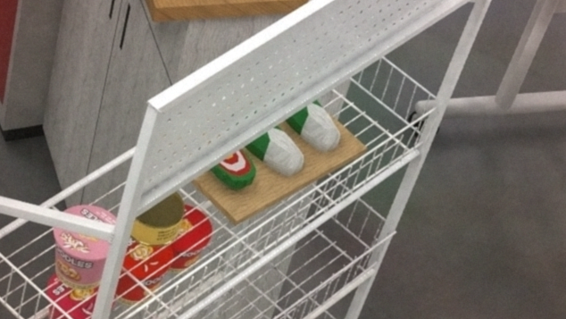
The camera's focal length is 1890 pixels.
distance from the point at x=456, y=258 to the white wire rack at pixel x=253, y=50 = 6 feet
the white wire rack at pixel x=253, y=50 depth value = 6 feet
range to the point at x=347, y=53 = 7 feet
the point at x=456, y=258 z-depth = 12 feet
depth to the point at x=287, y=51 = 7 feet
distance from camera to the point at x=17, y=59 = 12 feet
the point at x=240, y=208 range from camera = 8 feet
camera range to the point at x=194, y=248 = 9 feet
